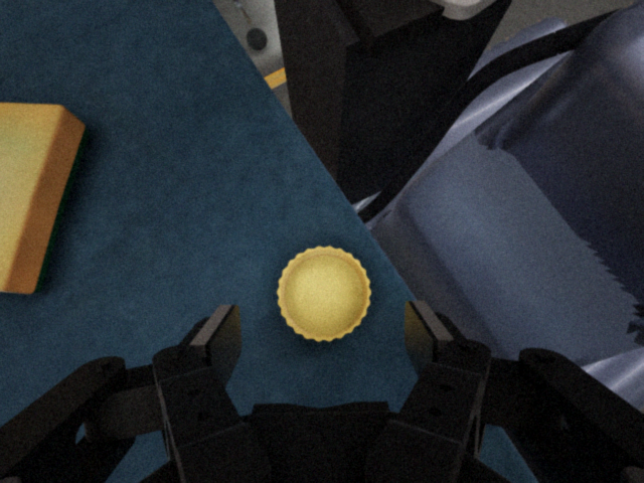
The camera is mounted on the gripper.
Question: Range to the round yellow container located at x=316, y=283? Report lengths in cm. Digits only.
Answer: 19.6

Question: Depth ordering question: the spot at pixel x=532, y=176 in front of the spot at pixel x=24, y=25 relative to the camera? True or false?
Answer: false

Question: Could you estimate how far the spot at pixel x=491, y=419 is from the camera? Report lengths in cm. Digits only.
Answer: 10.1

